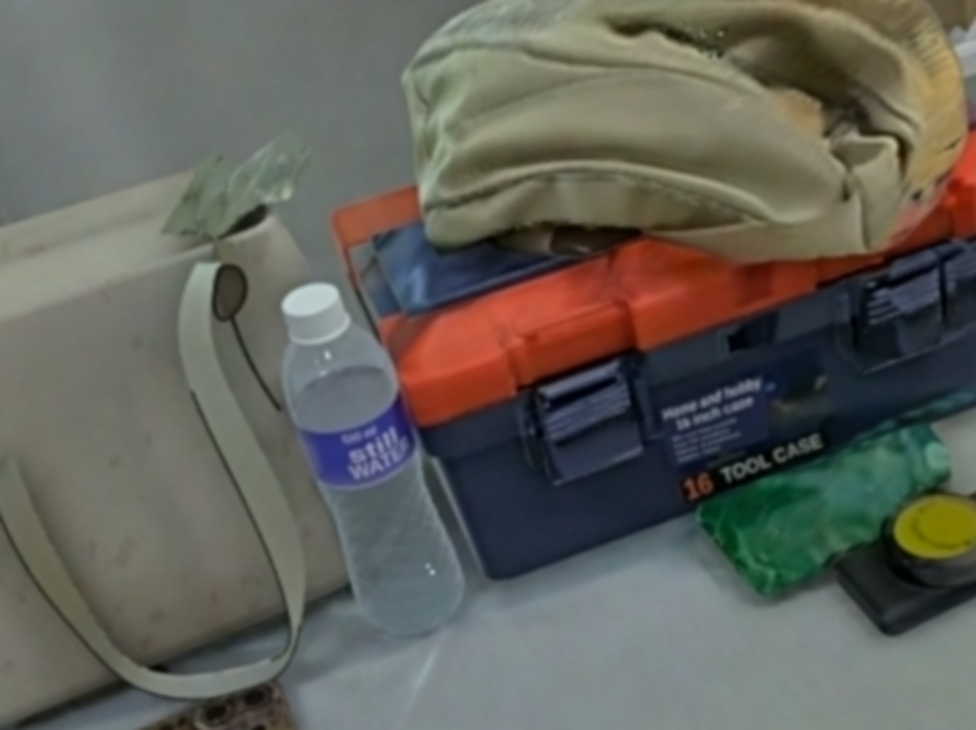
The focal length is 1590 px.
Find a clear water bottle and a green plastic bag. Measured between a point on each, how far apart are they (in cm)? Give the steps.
Clear water bottle: at (397, 576), depth: about 91.6 cm
Green plastic bag: at (745, 524), depth: about 94.5 cm
Offset in the image plane: about 20.5 cm
Depth offset = 94.5 - 91.6 = 2.9 cm
Total distance = sqrt(offset in the image plane^2 + depth offset^2) = sqrt(20.5^2 + 2.9^2) = 20.7 cm
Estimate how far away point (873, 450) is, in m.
0.97
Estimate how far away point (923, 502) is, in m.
0.92
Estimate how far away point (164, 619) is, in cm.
93.5
